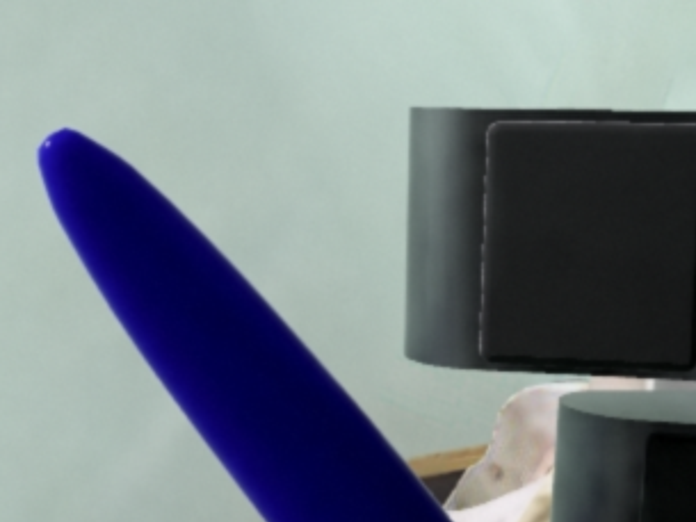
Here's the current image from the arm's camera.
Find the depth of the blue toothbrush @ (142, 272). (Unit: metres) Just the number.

0.112

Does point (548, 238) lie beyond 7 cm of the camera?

yes

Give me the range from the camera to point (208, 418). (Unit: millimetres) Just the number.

115

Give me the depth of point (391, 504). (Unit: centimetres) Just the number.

12.0

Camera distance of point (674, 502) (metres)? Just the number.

0.121

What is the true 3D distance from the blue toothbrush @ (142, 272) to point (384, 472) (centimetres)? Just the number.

2.8

